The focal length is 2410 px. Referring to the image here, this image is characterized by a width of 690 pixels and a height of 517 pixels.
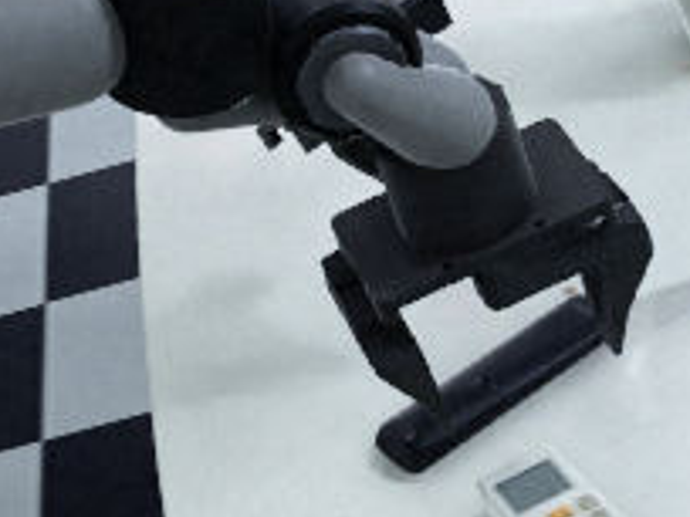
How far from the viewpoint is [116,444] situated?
8.016ft

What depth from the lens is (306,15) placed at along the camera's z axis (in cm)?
86.2

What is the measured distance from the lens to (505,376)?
3.993ft

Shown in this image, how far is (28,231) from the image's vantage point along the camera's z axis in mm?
2771

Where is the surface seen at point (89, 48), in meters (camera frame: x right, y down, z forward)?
(-0.087, -0.072, 0.833)

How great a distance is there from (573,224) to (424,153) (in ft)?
0.25

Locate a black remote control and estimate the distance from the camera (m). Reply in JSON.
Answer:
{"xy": [556, 342], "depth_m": 1.229}

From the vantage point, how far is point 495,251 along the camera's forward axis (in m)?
0.93

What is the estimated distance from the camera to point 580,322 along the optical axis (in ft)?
4.06

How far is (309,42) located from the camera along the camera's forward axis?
0.86 meters

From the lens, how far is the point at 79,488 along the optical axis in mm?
2408

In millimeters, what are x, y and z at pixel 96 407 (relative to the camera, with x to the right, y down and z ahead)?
(-255, 153, 2497)

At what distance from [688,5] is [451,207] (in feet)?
1.64
